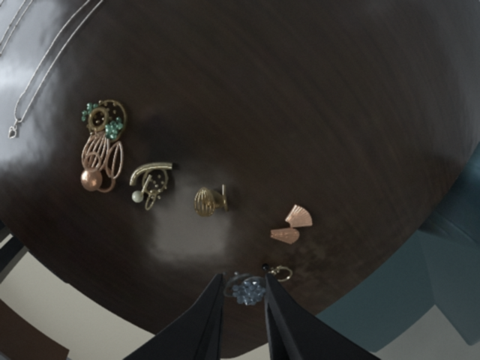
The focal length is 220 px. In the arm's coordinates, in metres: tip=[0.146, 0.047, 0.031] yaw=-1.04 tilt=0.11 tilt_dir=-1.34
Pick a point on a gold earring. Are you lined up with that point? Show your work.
Gold earring: pixel (209, 198)
Spot straight below the gripper: (234, 226)
Gap right in the image: about -0.015 m
Gap up in the image: about 0.027 m
Image right, in the arm's axes = (cos(yaw), sin(yaw)) = (cos(-1.04), sin(-1.04)) = (0.506, -0.862)
Image up, in the arm's axes = (-sin(yaw), cos(yaw)) = (0.862, 0.506)
Move = gap right * image right + gap up * image up = -0.015 * (0.506, -0.862) + 0.027 * (0.862, 0.506) = (0.016, 0.027) m
New position = tip + move = (0.146, 0.047) + (0.016, 0.027) = (0.162, 0.074) m
Distance to move = sqrt(0.016^2 + 0.027^2) = 0.031 m
Lined up (within 0.02 m)? 0.031 >= 0.02, so no
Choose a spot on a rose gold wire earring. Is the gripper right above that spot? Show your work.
Rose gold wire earring: pixel (101, 136)
Spot straight below the gripper: (234, 226)
Gap right in the image: about -0.081 m
Gap up in the image: about 0.071 m
Image right, in the arm's axes = (cos(yaw), sin(yaw)) = (cos(-1.04), sin(-1.04)) = (0.506, -0.862)
Image up, in the arm's axes = (-sin(yaw), cos(yaw)) = (0.862, 0.506)
Move = gap right * image right + gap up * image up = -0.081 * (0.506, -0.862) + 0.071 * (0.862, 0.506) = (0.020, 0.106) m
New position = tip + move = (0.146, 0.047) + (0.020, 0.106) = (0.166, 0.153) m
Distance to move = sqrt(0.020^2 + 0.106^2) = 0.108 m
Lined up (within 0.02 m)? 0.108 >= 0.02, so no
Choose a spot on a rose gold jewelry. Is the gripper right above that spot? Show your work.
Rose gold jewelry: pixel (94, 182)
Spot straight below the gripper: (234, 226)
Gap right in the image: about -0.090 m
Gap up in the image: about 0.042 m
Image right, in the arm's axes = (cos(yaw), sin(yaw)) = (cos(-1.04), sin(-1.04)) = (0.506, -0.862)
Image up, in the arm's axes = (-sin(yaw), cos(yaw)) = (0.862, 0.506)
Move = gap right * image right + gap up * image up = -0.090 * (0.506, -0.862) + 0.042 * (0.862, 0.506) = (-0.009, 0.099) m
New position = tip + move = (0.146, 0.047) + (-0.009, 0.099) = (0.137, 0.146) m
Distance to move = sqrt((-0.009)^2 + 0.099^2) = 0.099 m
Lined up (within 0.02 m)? 0.099 >= 0.02, so no
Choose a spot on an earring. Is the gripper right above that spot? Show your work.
Earring: pixel (104, 125)
Spot straight below the gripper: (234, 226)
Gap right in the image: about -0.076 m
Gap up in the image: about 0.077 m
Image right, in the arm's axes = (cos(yaw), sin(yaw)) = (cos(-1.04), sin(-1.04)) = (0.506, -0.862)
Image up, in the arm's axes = (-sin(yaw), cos(yaw)) = (0.862, 0.506)
Move = gap right * image right + gap up * image up = -0.076 * (0.506, -0.862) + 0.077 * (0.862, 0.506) = (0.028, 0.104) m
New position = tip + move = (0.146, 0.047) + (0.028, 0.104) = (0.174, 0.151) m
Distance to move = sqrt(0.028^2 + 0.104^2) = 0.108 m
Lined up (within 0.02 m)? 0.108 >= 0.02, so no
